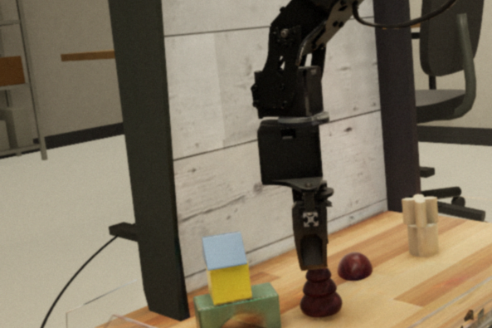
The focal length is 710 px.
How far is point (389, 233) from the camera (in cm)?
75.4
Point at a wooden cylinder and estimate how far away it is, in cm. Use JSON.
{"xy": [423, 239], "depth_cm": 66.8}
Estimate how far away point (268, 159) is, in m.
0.53
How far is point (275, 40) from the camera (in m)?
0.51
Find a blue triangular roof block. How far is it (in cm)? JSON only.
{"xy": [214, 259], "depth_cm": 51.8}
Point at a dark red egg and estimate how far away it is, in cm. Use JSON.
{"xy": [355, 265], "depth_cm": 63.3}
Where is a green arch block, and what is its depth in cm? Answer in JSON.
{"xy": [258, 313], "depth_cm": 53.3}
